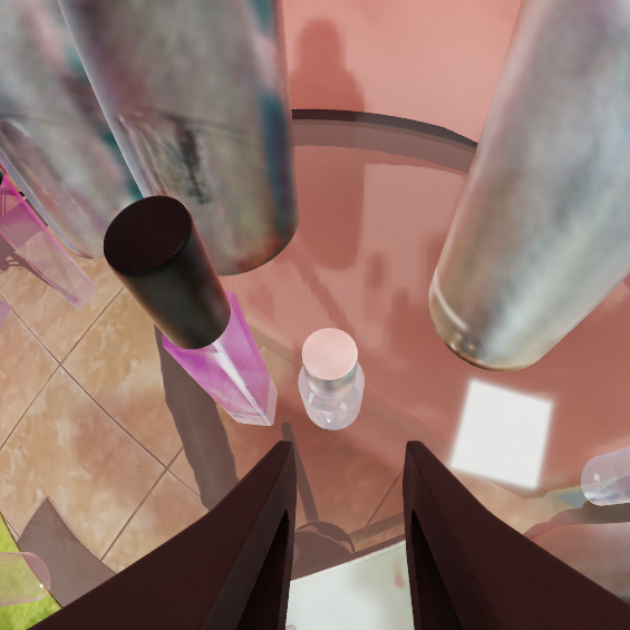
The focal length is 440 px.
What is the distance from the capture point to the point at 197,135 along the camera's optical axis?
133 millimetres

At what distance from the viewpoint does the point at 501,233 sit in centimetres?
11.6

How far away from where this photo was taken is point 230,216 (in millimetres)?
173

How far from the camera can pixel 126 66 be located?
4.16 inches

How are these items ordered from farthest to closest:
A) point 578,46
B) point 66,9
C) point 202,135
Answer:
point 202,135
point 66,9
point 578,46

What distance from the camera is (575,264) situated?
4.07 inches

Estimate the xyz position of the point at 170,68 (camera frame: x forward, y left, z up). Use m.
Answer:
(0.108, 0.043, 0.071)

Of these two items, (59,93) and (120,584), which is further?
(59,93)

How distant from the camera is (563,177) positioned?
0.279 ft

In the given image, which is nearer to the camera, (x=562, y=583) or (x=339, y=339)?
(x=562, y=583)

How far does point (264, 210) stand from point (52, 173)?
0.097 meters

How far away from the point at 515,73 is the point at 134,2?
9.8cm

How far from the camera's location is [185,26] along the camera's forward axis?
9.8 centimetres

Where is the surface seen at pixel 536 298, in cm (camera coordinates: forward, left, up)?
(12.3, -6.9, 0.5)

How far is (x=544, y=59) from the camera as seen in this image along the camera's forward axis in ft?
0.233

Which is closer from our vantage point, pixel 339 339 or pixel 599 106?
pixel 599 106

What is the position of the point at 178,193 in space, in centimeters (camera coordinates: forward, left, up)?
(15.7, 5.2, 4.6)

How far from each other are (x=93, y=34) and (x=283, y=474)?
0.125 metres

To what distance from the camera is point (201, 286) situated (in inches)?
3.25

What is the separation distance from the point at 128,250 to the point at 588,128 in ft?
0.302

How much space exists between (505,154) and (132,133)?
0.388ft

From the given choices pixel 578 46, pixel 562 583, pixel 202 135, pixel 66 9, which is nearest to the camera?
pixel 562 583

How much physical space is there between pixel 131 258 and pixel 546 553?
0.076 m
